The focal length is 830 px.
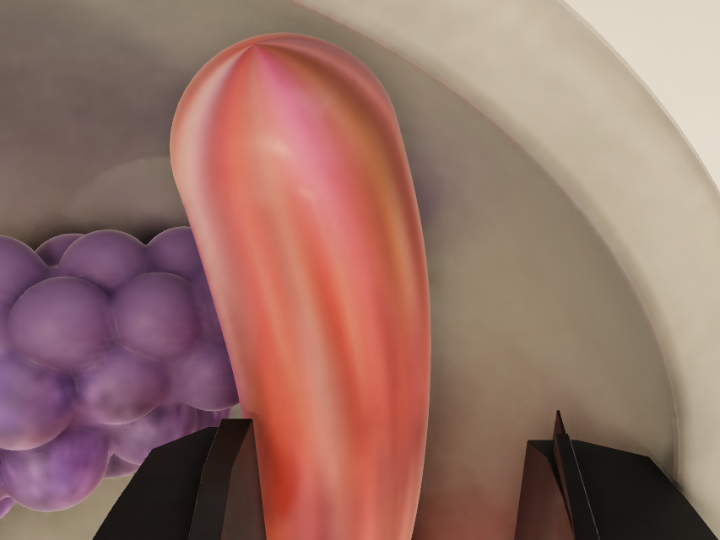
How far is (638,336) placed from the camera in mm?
92

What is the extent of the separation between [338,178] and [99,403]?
5.6cm

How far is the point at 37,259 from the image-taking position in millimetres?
125

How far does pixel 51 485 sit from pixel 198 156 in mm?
61

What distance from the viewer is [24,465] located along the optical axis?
118mm

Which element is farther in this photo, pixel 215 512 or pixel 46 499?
pixel 46 499

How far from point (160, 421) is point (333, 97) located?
65mm

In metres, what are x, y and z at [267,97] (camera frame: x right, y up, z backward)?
(-0.009, 0.017, -0.080)

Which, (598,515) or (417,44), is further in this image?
(598,515)

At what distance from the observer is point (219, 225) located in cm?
8.6

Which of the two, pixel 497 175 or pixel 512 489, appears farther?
pixel 512 489

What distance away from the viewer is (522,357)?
130 millimetres

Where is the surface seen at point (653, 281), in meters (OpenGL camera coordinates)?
(0.028, -0.001, -0.080)

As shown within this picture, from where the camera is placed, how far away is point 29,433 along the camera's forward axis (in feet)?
0.37

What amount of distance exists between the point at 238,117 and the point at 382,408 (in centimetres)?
4.0

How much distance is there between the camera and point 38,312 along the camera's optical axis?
112 mm

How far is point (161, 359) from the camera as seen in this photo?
120mm
